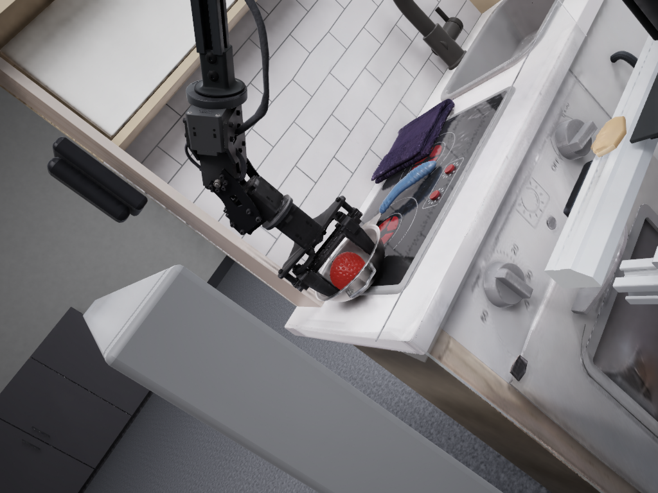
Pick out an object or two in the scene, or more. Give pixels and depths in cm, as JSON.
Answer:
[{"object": "oven knob", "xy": [500, 290], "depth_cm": 44.8}, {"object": "blue handled metal spoon", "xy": [420, 174], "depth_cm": 57.7}, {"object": "purple towel", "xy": [401, 156], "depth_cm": 66.0}]

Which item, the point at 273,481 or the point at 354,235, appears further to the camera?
the point at 273,481

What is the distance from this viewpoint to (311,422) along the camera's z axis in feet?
0.683

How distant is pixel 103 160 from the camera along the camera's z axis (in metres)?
0.579

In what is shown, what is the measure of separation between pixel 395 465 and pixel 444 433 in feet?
3.643

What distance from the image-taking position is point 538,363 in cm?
47.2

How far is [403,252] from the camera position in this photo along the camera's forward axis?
50.7 centimetres

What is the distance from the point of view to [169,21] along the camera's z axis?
0.566 metres

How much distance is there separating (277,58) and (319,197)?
19.7 centimetres

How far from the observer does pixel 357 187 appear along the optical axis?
2.379ft

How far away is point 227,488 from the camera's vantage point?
1974 millimetres

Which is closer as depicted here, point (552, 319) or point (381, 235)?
point (552, 319)

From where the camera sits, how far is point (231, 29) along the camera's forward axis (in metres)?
0.666

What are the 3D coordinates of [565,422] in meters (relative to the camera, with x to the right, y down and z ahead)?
(0.223, 0.167, 0.478)

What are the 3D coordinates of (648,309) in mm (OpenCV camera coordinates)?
(351, 69, 557)

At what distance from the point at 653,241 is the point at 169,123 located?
1.910 ft

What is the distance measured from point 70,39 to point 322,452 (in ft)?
1.651

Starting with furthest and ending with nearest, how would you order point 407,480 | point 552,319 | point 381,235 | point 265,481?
point 265,481 → point 381,235 → point 552,319 → point 407,480
